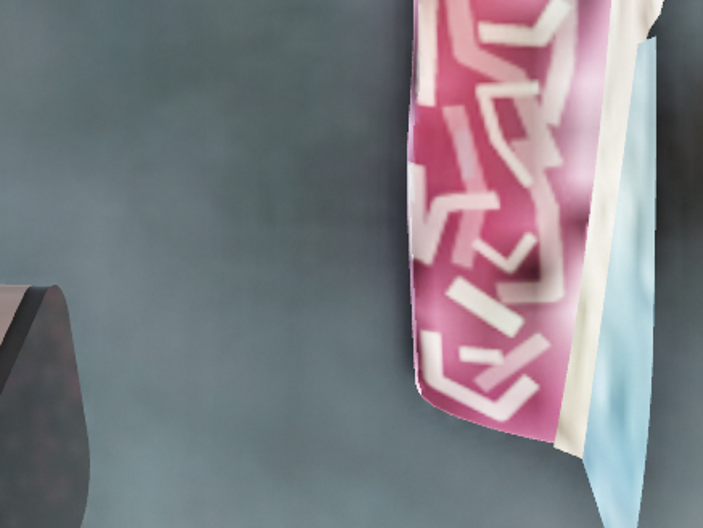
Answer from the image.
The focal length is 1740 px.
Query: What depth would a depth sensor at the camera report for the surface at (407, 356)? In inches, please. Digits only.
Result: 7.4
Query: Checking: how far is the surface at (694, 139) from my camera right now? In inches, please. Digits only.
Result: 6.8
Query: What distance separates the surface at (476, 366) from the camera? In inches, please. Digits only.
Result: 7.1
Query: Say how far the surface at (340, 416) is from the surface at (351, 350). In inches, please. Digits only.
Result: 0.3
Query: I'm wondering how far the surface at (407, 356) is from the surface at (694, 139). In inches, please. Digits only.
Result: 1.5
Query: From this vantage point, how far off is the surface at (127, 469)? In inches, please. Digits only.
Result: 7.7
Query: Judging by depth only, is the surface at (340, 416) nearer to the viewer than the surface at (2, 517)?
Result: no
